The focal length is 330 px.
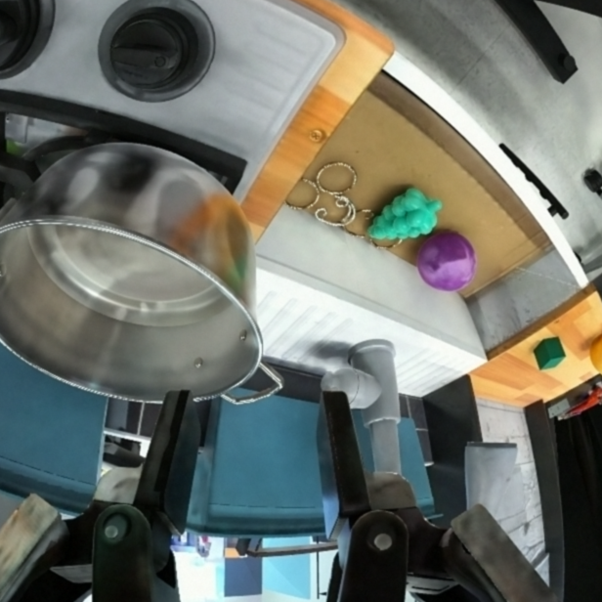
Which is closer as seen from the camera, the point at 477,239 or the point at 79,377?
the point at 79,377

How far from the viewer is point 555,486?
0.429 m

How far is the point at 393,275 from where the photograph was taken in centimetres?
33.8

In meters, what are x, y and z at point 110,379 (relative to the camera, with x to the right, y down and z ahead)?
(-0.108, 0.044, 0.161)

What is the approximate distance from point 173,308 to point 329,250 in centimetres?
15.1

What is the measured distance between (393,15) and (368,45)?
23.87 inches

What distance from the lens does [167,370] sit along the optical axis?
0.568 feet

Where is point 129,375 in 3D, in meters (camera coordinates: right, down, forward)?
(-0.099, 0.043, 0.167)

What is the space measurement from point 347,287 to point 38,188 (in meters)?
0.229

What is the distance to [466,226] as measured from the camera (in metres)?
0.312

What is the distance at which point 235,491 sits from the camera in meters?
0.200

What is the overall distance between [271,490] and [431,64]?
0.802 meters

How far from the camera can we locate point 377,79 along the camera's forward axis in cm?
18.9

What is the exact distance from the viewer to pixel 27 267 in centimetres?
12.7

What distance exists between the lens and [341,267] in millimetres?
284

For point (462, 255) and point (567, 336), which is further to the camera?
point (567, 336)

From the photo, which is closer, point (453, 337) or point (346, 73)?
point (346, 73)
